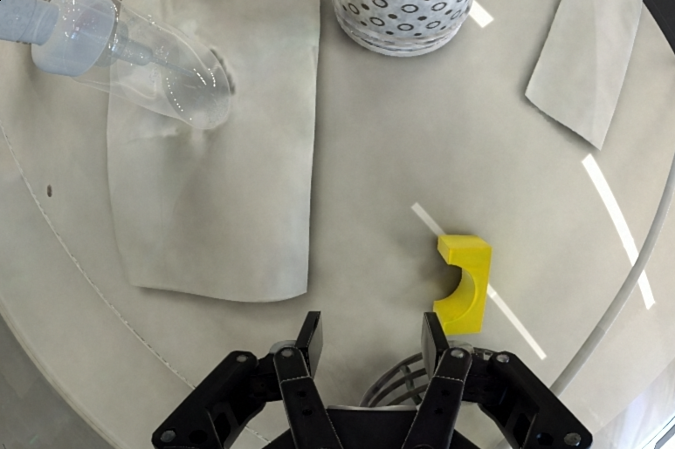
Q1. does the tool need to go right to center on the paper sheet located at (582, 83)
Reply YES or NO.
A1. YES

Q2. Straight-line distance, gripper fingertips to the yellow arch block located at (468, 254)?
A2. approx. 7.1 centimetres

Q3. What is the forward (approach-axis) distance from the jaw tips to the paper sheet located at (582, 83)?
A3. approx. 4.8 centimetres

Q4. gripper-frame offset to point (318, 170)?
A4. left 3.6 centimetres, then up 8.2 centimetres, then forward 5.6 centimetres

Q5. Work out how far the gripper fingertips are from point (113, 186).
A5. approx. 22.9 centimetres

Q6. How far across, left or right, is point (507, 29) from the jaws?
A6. right 9.7 centimetres

